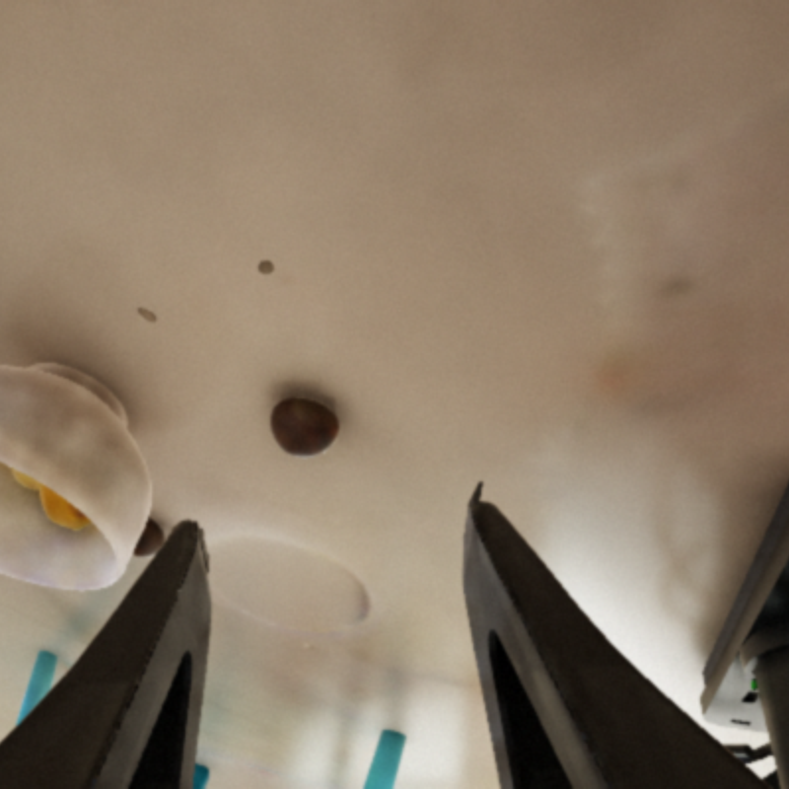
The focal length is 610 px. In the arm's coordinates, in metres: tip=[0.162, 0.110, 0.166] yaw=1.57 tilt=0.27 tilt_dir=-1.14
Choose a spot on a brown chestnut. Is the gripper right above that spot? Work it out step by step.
Brown chestnut: at (304, 417)
Where the gripper would land: (420, 204)
Error right in the image ≈ -0.036 m
Error up in the image ≈ -0.088 m
Image right, in the arm's axes = (cos(yaw), sin(yaw)) = (cos(1.57), sin(1.57)) = (0.001, 1.000)
Image up, in the arm's axes = (-sin(yaw), cos(yaw)) = (-1.000, 0.001)
Move = error right * image right + error up * image up = -0.036 * (0.001, 1.000) + (-0.088) * (-1.000, 0.001) = (0.088, -0.036) m
New position = tip + move = (0.162, 0.110) + (0.088, -0.036) = (0.250, 0.074) m
Distance to move = sqrt(0.088^2 + (-0.036)^2) = 0.095 m
Lined up (within 0.02 m)? 0.095 >= 0.02, so no
